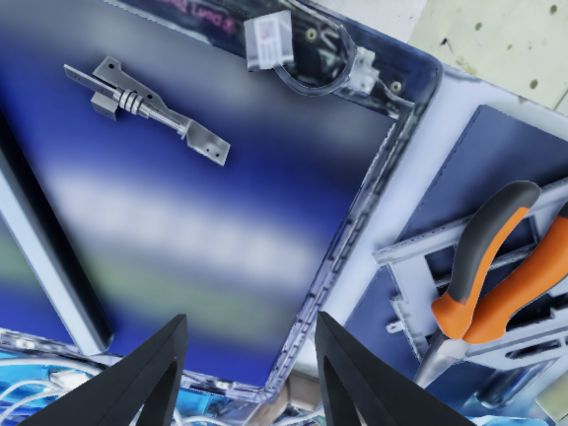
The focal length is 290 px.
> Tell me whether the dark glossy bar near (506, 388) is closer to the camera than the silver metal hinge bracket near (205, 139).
nope
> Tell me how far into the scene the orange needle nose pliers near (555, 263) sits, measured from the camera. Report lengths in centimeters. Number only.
17.2
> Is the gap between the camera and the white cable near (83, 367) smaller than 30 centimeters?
yep
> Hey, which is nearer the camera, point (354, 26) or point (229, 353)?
point (354, 26)
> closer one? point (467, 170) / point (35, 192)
point (35, 192)
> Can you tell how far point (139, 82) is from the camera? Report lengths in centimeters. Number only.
13.4
